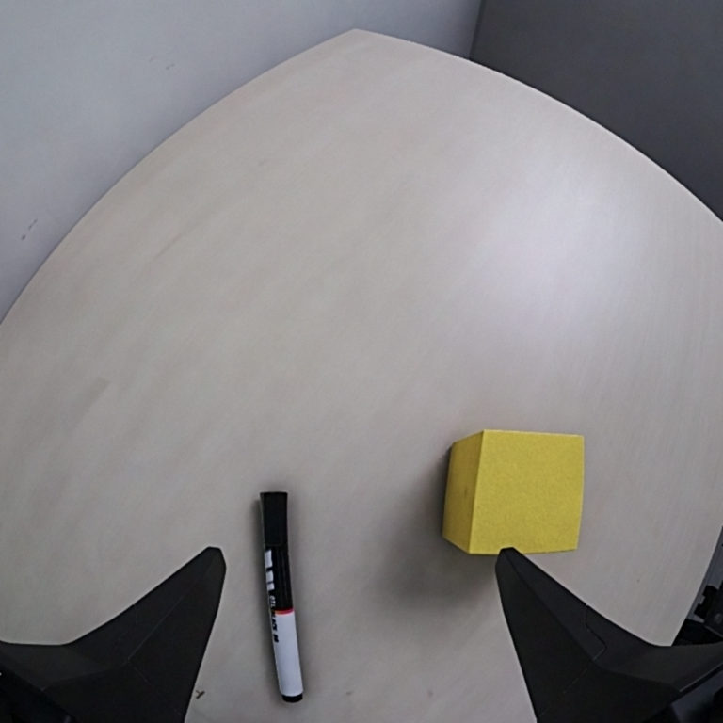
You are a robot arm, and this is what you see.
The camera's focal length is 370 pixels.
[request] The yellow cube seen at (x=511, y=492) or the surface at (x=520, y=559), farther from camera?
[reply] yellow cube seen at (x=511, y=492)
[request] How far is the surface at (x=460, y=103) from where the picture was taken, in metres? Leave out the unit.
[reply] 0.340
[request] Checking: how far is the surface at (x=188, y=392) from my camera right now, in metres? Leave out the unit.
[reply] 0.230
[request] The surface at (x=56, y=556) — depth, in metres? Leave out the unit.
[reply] 0.185
